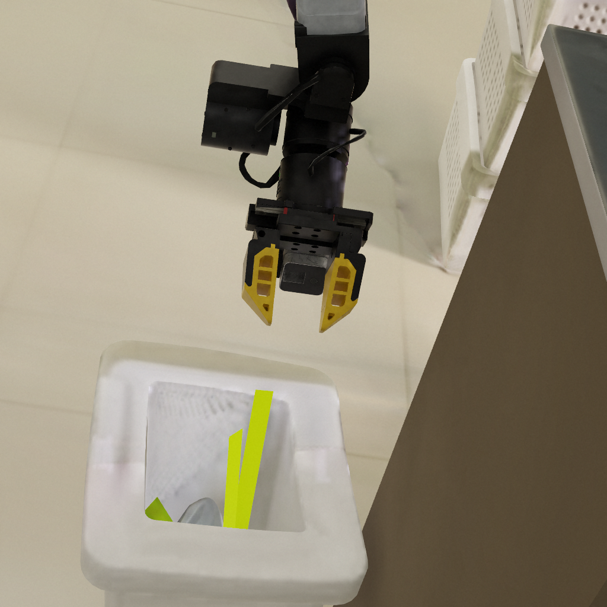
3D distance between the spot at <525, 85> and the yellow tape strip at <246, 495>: 0.81 metres
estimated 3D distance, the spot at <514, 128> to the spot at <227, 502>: 0.86 metres
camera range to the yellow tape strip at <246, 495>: 1.19 metres
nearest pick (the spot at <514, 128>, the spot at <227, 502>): The spot at <227, 502>
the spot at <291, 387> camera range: 1.15 metres
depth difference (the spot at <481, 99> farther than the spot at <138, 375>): 0.79 metres
